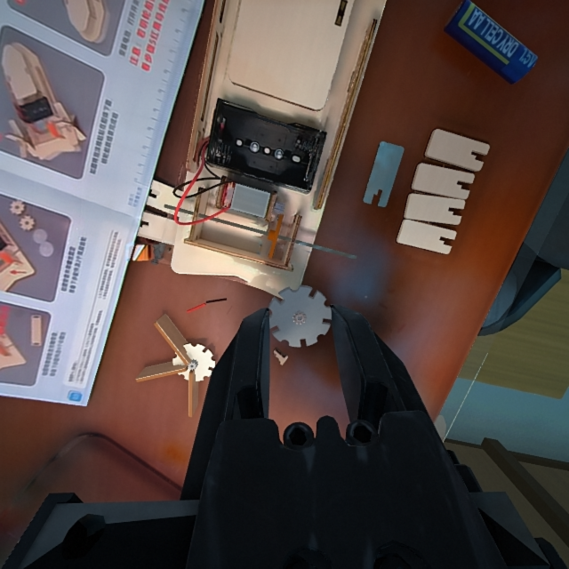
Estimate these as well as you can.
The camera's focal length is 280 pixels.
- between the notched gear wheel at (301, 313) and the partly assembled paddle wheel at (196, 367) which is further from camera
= partly assembled paddle wheel
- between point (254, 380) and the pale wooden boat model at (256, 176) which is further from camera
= pale wooden boat model at (256, 176)
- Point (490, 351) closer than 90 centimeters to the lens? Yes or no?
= yes
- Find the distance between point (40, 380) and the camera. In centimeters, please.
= 18.3
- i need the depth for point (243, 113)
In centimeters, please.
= 15.1
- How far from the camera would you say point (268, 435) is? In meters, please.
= 0.044
